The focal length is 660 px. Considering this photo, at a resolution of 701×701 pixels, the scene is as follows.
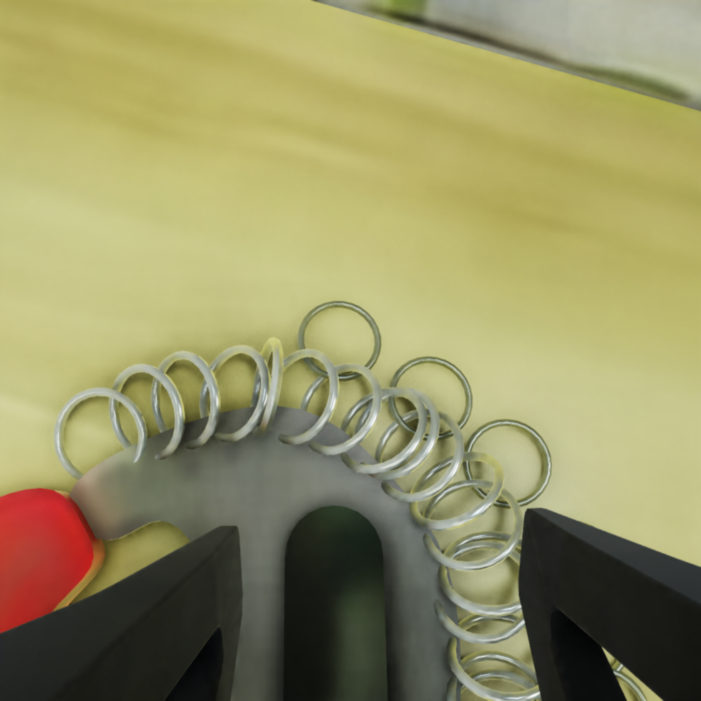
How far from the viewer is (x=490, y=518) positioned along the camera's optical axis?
0.539 ft

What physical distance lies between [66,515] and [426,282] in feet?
0.353

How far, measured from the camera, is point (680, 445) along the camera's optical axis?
17.1 cm

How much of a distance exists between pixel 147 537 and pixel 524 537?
0.103 m

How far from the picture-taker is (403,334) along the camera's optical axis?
0.579 ft

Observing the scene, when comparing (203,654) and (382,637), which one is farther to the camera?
(382,637)

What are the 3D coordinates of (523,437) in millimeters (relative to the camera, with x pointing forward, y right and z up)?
(170, 45, -23)

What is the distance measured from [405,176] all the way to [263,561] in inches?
4.39

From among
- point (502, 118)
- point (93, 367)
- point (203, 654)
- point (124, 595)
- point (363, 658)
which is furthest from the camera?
point (502, 118)

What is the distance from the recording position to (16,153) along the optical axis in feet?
0.615

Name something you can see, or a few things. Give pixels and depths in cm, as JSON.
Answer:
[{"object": "grey keyring rack", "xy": [175, 467], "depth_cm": 16.0}]

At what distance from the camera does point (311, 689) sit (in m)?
0.143

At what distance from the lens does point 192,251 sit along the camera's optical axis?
181mm

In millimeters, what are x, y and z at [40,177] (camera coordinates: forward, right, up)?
(186, -87, 49)

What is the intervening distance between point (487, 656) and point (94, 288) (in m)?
0.136

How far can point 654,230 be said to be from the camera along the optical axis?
18.6 cm

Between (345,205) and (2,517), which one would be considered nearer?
(2,517)

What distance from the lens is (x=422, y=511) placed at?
0.539 ft
